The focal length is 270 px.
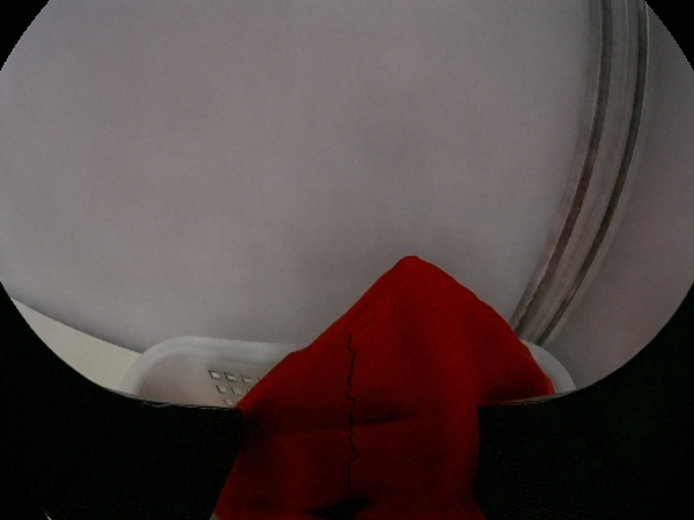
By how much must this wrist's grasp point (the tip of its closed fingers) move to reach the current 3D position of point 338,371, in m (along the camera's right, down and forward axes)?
(-0.003, -0.014, 0.006)

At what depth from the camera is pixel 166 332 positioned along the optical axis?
0.762 ft

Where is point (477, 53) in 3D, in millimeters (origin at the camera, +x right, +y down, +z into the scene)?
(60, -94, 89)

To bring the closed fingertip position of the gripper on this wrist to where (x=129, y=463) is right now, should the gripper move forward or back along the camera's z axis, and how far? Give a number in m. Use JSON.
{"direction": "back", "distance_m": 0.061}

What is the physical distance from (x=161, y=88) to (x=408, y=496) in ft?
0.707

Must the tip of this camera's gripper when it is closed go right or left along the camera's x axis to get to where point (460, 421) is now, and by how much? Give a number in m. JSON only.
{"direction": "right", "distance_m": 0.036}

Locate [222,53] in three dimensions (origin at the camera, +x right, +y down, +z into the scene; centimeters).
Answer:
(-6.0, -10.0, 9.5)

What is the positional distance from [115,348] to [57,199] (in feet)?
0.627

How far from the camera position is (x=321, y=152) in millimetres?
125

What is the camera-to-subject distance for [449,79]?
0.324 feet

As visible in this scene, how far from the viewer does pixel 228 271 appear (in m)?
0.175

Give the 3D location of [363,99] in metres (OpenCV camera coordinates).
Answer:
(0.008, -0.073, 0.109)

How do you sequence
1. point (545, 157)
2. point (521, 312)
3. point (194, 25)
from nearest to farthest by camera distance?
point (194, 25)
point (545, 157)
point (521, 312)

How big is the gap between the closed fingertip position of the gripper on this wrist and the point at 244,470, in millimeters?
52

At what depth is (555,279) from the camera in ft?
0.425

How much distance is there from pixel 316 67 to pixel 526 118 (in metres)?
0.105

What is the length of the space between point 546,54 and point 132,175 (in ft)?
0.819

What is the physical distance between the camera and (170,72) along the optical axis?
9.8 centimetres

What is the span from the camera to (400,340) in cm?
9.5

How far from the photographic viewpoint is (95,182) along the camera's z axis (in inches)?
5.35

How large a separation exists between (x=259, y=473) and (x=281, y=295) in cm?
12.0

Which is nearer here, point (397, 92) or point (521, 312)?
point (397, 92)

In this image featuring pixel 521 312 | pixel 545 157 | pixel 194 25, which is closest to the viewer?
pixel 194 25

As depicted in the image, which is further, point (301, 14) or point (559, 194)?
point (559, 194)

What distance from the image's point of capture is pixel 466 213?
5.43 inches

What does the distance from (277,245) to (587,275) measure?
191 millimetres

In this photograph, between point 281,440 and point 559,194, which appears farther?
point 559,194
